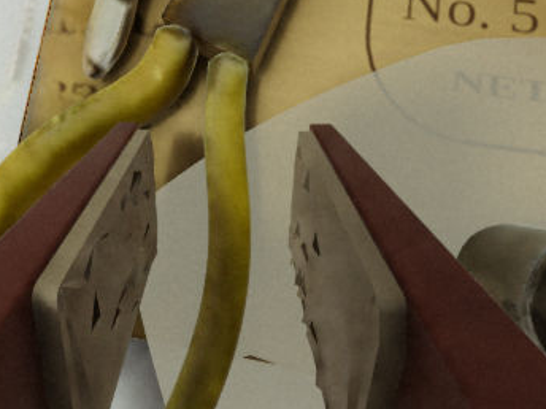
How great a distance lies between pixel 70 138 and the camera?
0.072 meters

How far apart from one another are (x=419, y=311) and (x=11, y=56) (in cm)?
13.9

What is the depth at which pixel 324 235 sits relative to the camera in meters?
0.047

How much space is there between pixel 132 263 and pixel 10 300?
0.024 m

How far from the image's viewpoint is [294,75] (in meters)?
0.087

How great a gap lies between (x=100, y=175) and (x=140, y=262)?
0.055 feet

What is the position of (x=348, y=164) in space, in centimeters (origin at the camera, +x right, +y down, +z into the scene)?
(0.9, -0.5, 5.3)

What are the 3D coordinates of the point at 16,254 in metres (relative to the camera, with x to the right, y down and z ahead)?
(-0.021, 0.004, 0.032)

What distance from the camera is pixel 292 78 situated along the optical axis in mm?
87

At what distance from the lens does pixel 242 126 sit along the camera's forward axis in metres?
0.076

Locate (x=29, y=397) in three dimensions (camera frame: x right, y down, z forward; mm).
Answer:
(-19, 14, 31)

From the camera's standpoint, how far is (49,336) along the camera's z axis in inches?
1.24

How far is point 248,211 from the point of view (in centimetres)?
7.6

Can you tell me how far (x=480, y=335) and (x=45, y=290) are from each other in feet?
0.098

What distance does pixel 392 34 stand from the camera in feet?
0.291

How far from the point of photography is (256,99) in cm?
8.6
